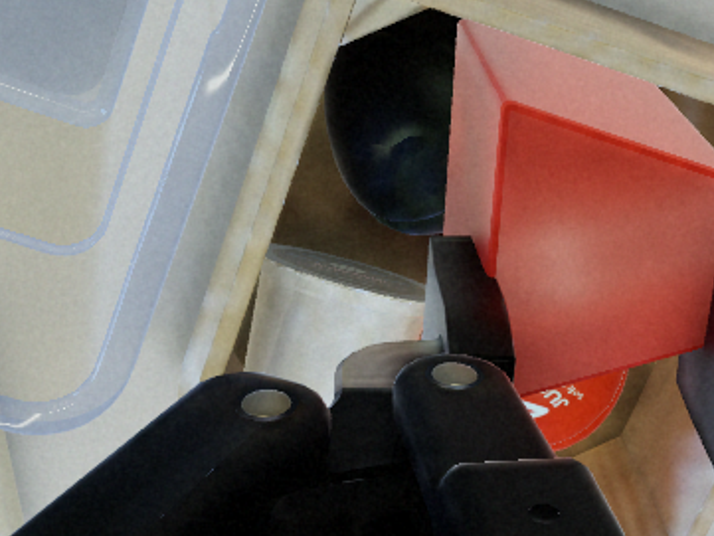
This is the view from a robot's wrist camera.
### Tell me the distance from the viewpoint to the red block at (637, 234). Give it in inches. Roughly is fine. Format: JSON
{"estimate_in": 6}

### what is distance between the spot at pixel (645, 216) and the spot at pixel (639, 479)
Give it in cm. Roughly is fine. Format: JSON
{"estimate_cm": 22}

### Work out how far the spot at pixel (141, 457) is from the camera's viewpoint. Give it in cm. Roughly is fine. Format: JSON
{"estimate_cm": 11}

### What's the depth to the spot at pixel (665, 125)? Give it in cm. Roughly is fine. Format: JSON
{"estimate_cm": 17}

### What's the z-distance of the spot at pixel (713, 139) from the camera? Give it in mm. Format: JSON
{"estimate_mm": 344}

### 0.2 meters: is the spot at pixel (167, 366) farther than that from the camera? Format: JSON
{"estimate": true}

